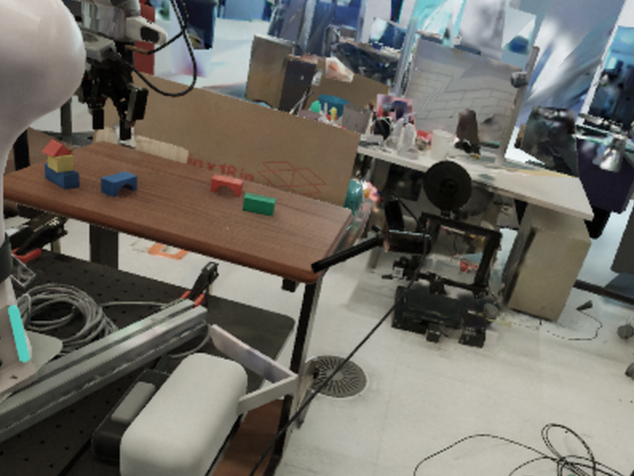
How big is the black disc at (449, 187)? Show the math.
Real size ≈ 19.3 cm
Edges: (429, 167), (466, 203)
Size in the image = √((466 − 429)² + (203 − 167)²) = 52 px
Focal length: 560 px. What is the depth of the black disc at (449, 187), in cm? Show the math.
Distance from the camera = focal length × real size ÷ size in the image = 560 × 19.3 ÷ 52 = 207.8 cm
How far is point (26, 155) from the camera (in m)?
1.93
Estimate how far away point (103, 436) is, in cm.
58.8
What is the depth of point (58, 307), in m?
0.77
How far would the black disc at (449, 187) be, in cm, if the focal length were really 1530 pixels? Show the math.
Distance from the camera = focal length × real size ÷ size in the image = 1530 × 19.3 ÷ 52 = 567.9 cm
